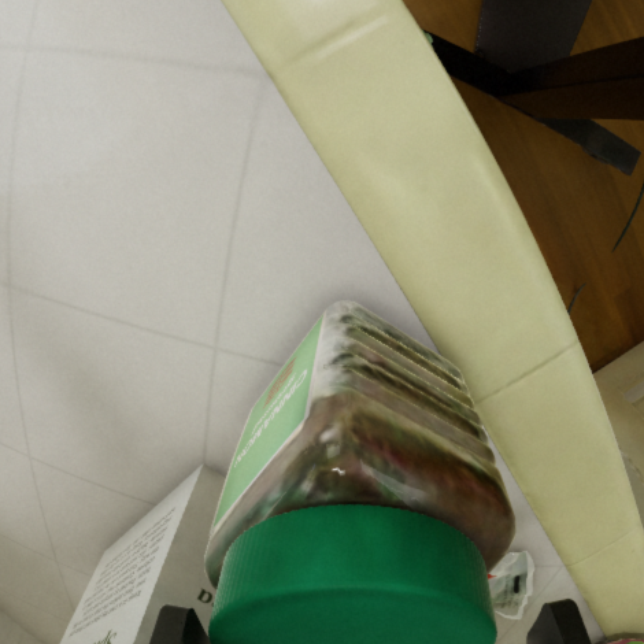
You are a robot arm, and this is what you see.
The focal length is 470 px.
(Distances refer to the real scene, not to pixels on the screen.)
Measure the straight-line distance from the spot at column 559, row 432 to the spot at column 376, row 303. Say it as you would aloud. one hundred nine millimetres
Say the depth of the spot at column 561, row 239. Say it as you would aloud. one thousand fifty-three millimetres
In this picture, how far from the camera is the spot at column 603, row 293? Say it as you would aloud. one thousand one hundred millimetres
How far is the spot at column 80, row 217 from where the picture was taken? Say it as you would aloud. one hundred seventy-eight millimetres
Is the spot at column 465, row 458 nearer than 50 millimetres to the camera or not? no
